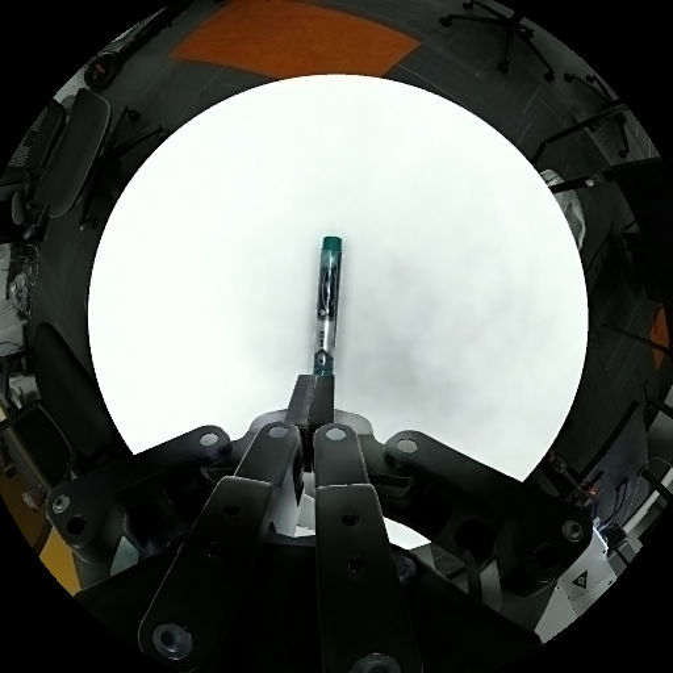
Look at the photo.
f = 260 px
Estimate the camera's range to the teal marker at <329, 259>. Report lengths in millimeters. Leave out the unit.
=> 167
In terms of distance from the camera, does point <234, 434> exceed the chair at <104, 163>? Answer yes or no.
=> No
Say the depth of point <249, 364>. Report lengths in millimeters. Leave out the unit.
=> 208
